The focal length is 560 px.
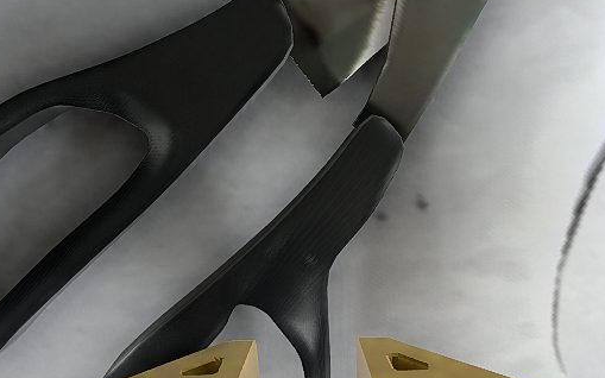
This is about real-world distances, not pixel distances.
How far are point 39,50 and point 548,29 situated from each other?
8.4 cm

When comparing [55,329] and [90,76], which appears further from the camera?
[55,329]

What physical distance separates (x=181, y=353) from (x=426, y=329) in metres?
0.04

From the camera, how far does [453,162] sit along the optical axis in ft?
0.32

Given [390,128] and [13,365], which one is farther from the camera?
[13,365]

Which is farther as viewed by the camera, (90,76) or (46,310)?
(46,310)

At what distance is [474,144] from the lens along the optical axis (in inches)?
3.75

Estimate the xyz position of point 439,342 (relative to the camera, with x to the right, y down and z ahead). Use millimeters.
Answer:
(26, 29, 103)

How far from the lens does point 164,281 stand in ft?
0.33

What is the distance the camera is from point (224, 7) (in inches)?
3.20

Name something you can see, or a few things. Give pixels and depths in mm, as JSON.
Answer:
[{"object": "black handled scissors", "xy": [197, 81], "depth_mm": 83}]

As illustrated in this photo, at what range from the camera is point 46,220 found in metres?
0.10

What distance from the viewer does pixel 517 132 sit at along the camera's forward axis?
3.73 inches

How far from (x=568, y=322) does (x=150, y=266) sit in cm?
7.8

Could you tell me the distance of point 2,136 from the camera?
3.37 inches

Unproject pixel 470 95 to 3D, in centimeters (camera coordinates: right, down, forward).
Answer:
(2.8, -1.6, 9.4)

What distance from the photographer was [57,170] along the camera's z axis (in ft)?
0.32

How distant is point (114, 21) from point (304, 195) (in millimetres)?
43
